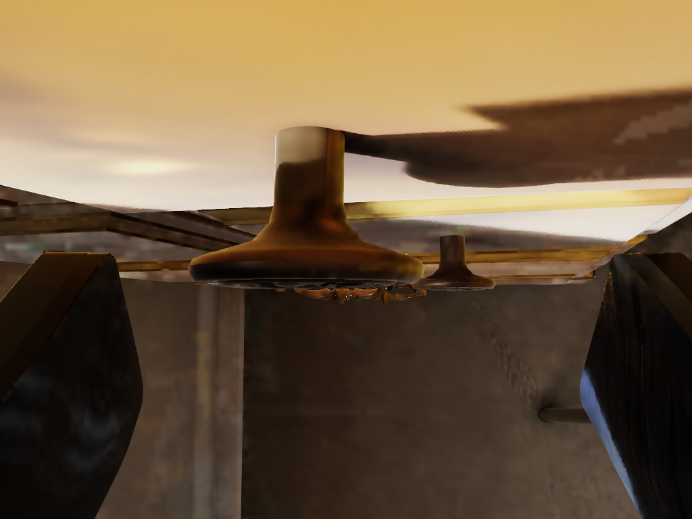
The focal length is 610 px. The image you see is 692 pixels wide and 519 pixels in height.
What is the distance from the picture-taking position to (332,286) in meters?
0.081

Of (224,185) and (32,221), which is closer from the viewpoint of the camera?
(224,185)

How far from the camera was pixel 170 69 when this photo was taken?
0.200 feet

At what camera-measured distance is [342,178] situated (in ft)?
0.271

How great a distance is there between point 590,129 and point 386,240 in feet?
0.541

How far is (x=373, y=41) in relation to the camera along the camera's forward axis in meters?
0.054

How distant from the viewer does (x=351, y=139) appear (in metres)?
0.086

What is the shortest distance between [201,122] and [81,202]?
0.073 metres

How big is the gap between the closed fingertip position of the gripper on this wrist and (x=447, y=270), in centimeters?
15.8

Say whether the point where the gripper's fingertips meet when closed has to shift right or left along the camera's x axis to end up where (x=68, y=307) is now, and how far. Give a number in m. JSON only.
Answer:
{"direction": "left", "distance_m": 0.028}

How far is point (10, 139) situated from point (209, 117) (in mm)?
32

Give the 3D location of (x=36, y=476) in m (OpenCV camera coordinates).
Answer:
(-0.025, 0.018, 0.050)

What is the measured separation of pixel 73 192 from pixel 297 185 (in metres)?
0.068

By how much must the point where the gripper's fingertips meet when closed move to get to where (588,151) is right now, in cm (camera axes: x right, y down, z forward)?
(3.4, -2.3, 1.9)

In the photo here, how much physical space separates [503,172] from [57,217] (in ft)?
0.553

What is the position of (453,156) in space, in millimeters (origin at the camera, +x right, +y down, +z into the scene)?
(17, -16, 96)

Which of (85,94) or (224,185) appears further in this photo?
(224,185)

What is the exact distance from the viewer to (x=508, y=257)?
0.327 meters

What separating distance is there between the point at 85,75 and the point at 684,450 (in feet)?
0.218

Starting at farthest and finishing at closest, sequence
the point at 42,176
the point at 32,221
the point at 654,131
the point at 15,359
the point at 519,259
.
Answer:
the point at 519,259 → the point at 32,221 → the point at 42,176 → the point at 654,131 → the point at 15,359

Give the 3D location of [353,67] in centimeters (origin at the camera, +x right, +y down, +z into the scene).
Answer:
(0.1, -1.9, 6.0)

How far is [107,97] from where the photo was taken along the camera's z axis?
6.9cm

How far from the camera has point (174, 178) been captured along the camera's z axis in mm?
113

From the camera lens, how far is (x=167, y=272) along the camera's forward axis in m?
0.394

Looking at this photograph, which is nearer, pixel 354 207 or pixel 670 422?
pixel 670 422

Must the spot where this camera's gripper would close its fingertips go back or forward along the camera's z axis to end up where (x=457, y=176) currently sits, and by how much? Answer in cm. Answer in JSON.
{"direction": "forward", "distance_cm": 3.7}

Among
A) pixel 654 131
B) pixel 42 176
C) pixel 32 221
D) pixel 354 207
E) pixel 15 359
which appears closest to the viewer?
pixel 15 359
